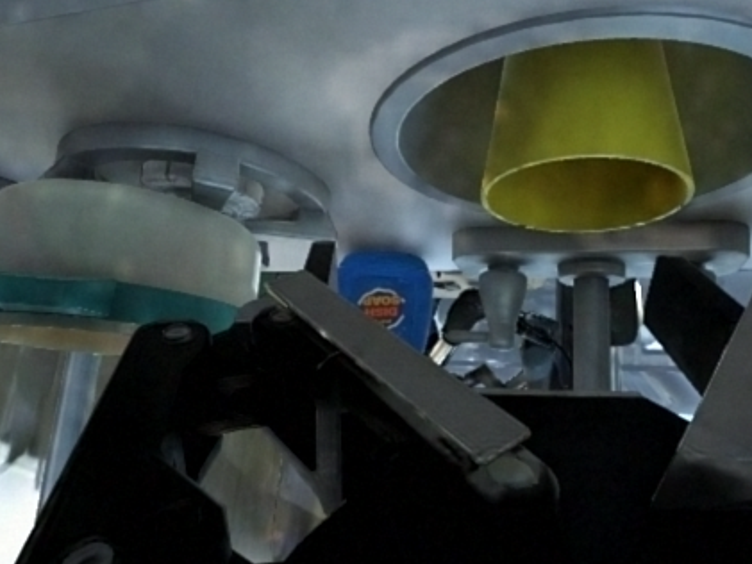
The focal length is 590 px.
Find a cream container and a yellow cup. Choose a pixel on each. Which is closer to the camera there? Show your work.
Cream container: at (165, 254), depth ≈ 22.8 cm
Yellow cup: at (576, 109), depth ≈ 19.8 cm
Depths: 19.8 < 22.8
Closer: yellow cup
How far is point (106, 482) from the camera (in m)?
0.075
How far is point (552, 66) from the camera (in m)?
0.209
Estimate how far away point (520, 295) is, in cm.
33.8
